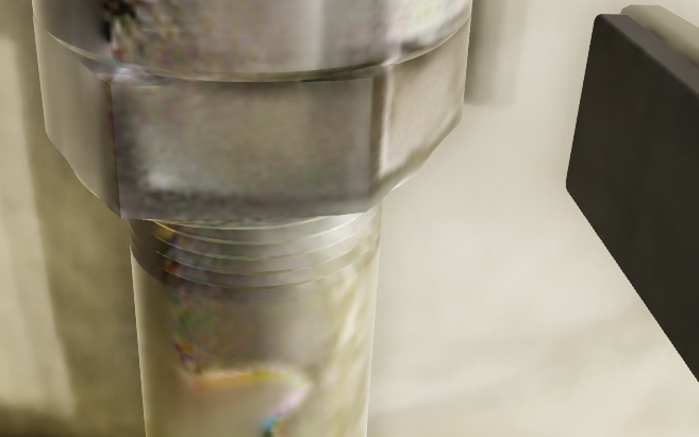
Query: If I'm looking through this camera, how far away is the surface at (231, 149) (cm)?
Result: 9
Query: If I'm looking through this camera, how far away is the surface at (372, 97) (cm)?
Result: 8
Query: If I'm looking through this camera, how far away is the surface at (672, 103) (cm)?
Result: 8
Query: If I'm looking through this camera, how far away is the surface at (360, 244) (cm)?
Result: 11
Query: If I'm looking through this camera, how far away is the surface at (623, 194) (cm)?
Result: 9
Query: If I'm looking through this camera, how far away is the surface at (644, 110) (cm)?
Result: 9
Query: Give me the direct distance from the surface at (653, 144) to the surface at (360, 244). Answer in cm.
Result: 3
Query: Depth reading at the surface at (653, 144) (cm)?
Result: 9
